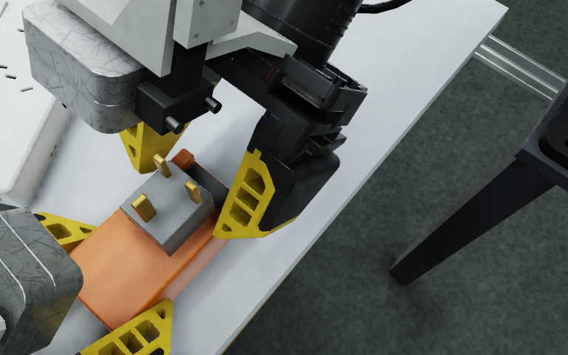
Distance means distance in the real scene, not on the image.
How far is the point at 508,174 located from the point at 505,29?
0.87 m

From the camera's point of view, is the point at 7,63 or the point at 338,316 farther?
the point at 338,316

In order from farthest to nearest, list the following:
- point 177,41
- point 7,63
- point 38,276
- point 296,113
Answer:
point 7,63, point 296,113, point 38,276, point 177,41

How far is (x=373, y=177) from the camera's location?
990 mm

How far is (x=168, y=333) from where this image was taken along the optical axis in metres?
0.23

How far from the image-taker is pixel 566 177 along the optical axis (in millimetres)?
297

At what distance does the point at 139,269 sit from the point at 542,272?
2.994 feet

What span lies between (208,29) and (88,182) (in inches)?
8.44

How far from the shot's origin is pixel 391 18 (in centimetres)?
36.6

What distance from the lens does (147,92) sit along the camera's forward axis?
0.14m

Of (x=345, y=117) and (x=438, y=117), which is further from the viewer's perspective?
(x=438, y=117)

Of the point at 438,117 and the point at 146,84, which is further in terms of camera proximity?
the point at 438,117

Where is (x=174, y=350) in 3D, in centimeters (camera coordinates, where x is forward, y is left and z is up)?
(26.0, 6.2, -9.8)

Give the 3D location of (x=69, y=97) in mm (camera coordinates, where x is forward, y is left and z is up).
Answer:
(142, 67, 25)

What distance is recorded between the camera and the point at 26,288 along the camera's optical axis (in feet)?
0.46

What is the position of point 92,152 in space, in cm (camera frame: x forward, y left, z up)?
(30.8, 12.9, 1.7)

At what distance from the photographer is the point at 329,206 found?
29.9cm

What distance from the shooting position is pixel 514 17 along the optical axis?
46.86 inches

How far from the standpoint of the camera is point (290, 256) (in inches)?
11.22

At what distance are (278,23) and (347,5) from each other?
3.0 centimetres

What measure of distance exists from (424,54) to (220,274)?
0.23 meters

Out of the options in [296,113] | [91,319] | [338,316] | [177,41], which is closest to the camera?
[177,41]

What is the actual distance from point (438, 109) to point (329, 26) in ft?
3.11
